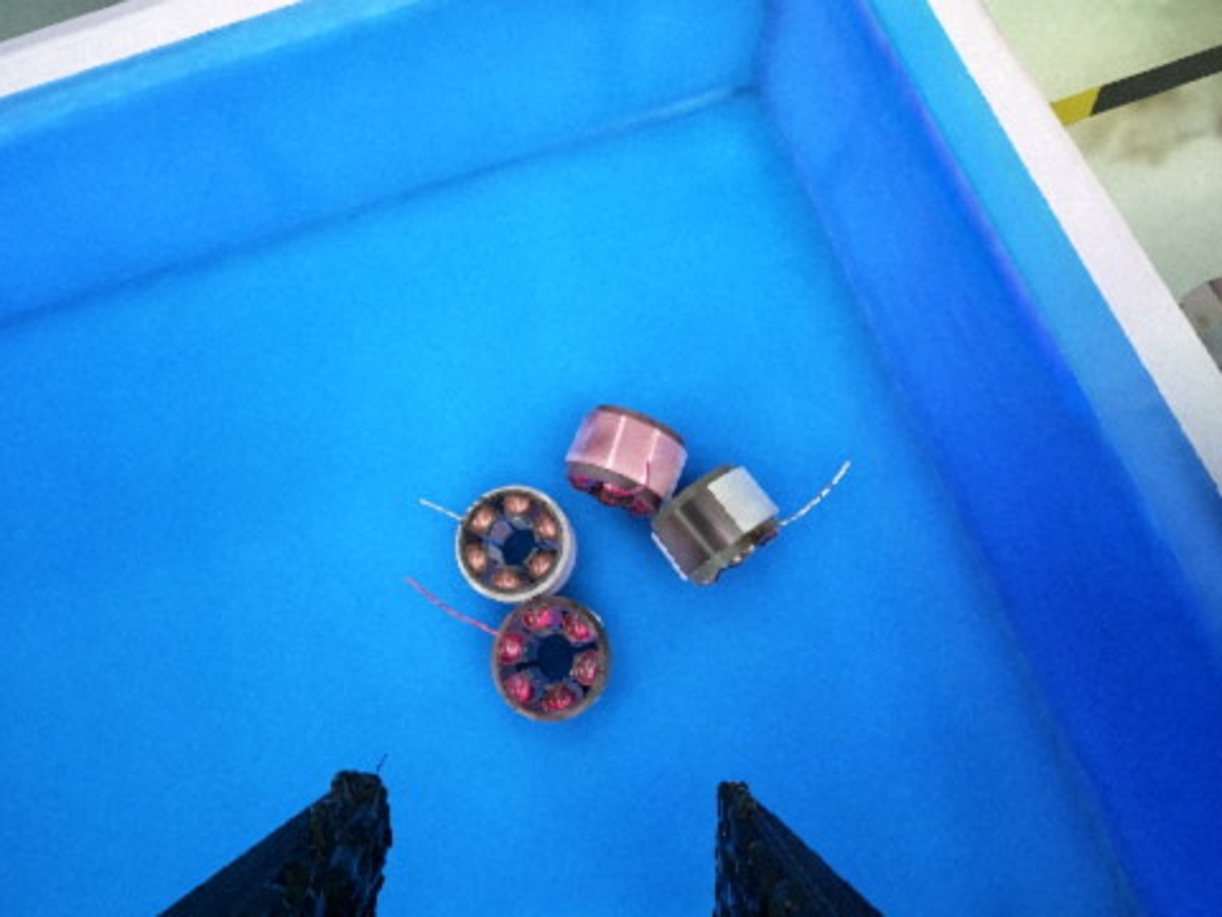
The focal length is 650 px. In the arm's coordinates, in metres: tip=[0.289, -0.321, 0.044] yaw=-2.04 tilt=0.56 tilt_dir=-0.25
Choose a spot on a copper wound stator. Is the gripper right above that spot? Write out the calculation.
Copper wound stator: at (533, 515)
Spot straight below the gripper: (612, 721)
Error right in the picture ≈ -0.026 m
Error up in the picture ≈ 0.062 m
Picture right, in the arm's axes = (cos(yaw), sin(yaw)) = (cos(-2.04), sin(-2.04)) = (-0.452, -0.892)
Picture up, in the arm's axes = (-sin(yaw), cos(yaw)) = (0.892, -0.452)
Move = error right · picture right + error up · picture up = -0.026 · (-0.452, -0.892) + 0.062 · (0.892, -0.452) = (0.067, -0.005) m
New position = tip + move = (0.289, -0.321) + (0.067, -0.005) = (0.356, -0.326) m
Distance to move = √(0.067² + (-0.005)²) = 0.067 m
Lined up (within 0.02 m)? 0.067 ≥ 0.02, so no
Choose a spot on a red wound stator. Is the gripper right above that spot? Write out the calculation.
Red wound stator: at (617, 475)
Spot straight below the gripper: (612, 721)
Error right in the picture ≈ 0.002 m
Error up in the picture ≈ 0.072 m
Picture right, in the arm's axes = (cos(yaw), sin(yaw)) = (cos(-2.04), sin(-2.04)) = (-0.452, -0.892)
Picture up, in the arm's axes = (-sin(yaw), cos(yaw)) = (0.892, -0.452)
Move = error right · picture right + error up · picture up = 0.002 · (-0.452, -0.892) + 0.072 · (0.892, -0.452) = (0.063, -0.034) m
New position = tip + move = (0.289, -0.321) + (0.063, -0.034) = (0.352, -0.355) m
Distance to move = √(0.063² + (-0.034)²) = 0.072 m
Lined up (within 0.02 m)? 0.072 ≥ 0.02, so no
